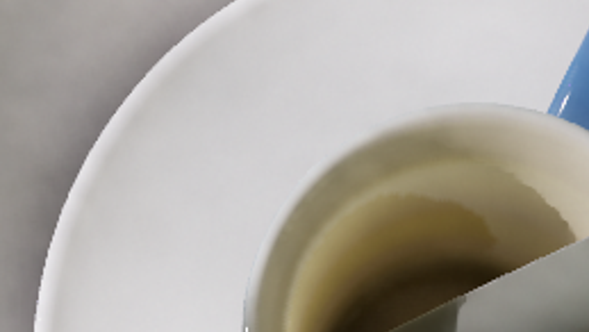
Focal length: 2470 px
So how far away from us is the surface at column 85, row 3 in this picture?
(A) 41.7cm (B) 75.6cm (C) 137.0cm (D) 23.0cm

(A) 41.7cm

how much further back is the surface at column 139, row 19 compared to the surface at column 587, row 251
(A) 8.7cm (B) 16.7cm

(A) 8.7cm

Find the depth of the surface at column 533, row 194.
(A) 17.0cm (B) 8.2cm (C) 35.4cm

(C) 35.4cm

i need the depth for the surface at column 483, row 14
(A) 40.5cm (B) 64.9cm

(A) 40.5cm

